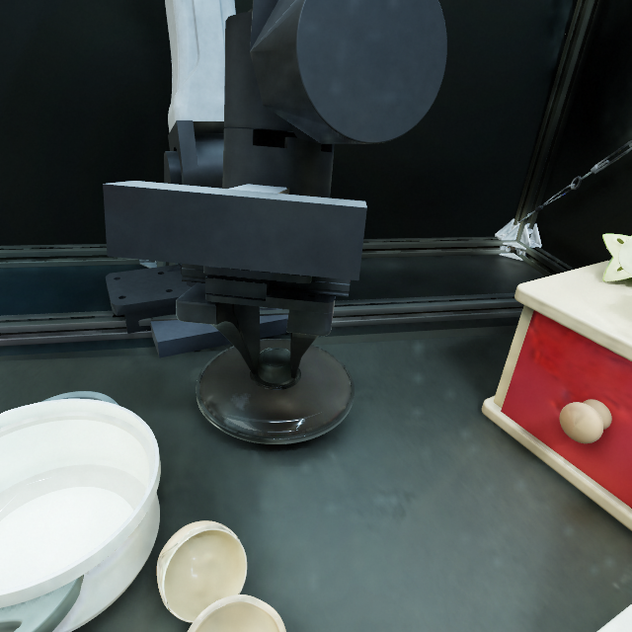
- I need to know: is point (141, 345) over 1 metre from the camera? (Y/N)
- N
- How far is point (201, 482) from where the picture was taken in meters? No need to be exact.
- About 0.29 metres from the camera.
- If I drew a straight line from point (201, 482) to point (207, 89), how long would it be in meters? No need to be exact.
- 0.28 metres or so.
- Report the depth value at point (466, 276). Answer in meters. No need to be exact.
- Estimated at 0.60 metres.
- Estimate the real-world distance between point (466, 276) and point (295, 351). Answer in meters. No need to be exact.
- That's roughly 0.38 metres.
- Say which is more distant from the camera: point (295, 351) or point (207, 89).
- Point (207, 89) is deeper.
